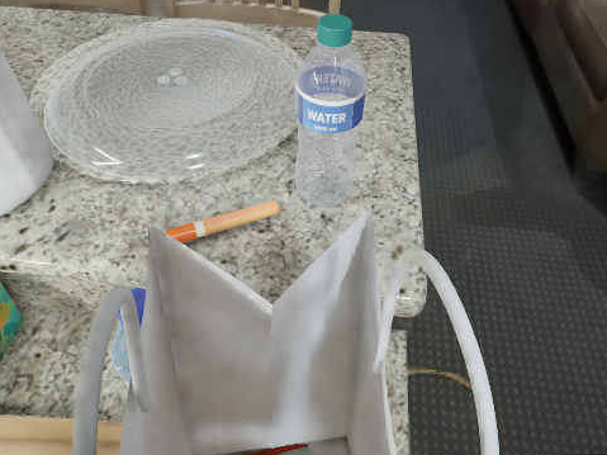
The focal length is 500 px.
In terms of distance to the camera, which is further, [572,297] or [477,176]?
[477,176]

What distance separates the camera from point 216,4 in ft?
4.20

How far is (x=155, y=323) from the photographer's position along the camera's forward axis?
0.830 ft

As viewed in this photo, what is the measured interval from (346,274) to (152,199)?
1.085 ft

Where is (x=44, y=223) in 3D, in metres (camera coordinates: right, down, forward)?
(-0.270, -0.005, 0.519)

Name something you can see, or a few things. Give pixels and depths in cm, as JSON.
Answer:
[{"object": "clear water bottle", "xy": [333, 110], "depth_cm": 43.1}, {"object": "white paper bag", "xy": [223, 374], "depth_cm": 32.2}, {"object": "round plate", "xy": [131, 100], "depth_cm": 60.2}]

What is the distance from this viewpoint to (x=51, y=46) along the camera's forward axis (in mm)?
738

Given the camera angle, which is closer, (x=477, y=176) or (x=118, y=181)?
(x=118, y=181)

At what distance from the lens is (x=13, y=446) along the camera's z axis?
1.608 feet

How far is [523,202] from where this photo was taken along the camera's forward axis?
6.122 ft

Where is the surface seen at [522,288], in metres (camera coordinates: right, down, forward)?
(0.710, 0.192, 1.627)

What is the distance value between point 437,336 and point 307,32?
3.462 ft

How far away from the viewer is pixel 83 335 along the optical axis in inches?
22.38

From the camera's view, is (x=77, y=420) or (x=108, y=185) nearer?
(x=77, y=420)

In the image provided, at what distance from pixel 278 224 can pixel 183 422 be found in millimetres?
211

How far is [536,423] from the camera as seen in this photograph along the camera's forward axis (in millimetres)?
1363

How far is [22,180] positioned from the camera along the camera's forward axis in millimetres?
521

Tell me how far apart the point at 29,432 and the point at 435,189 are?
1646 mm
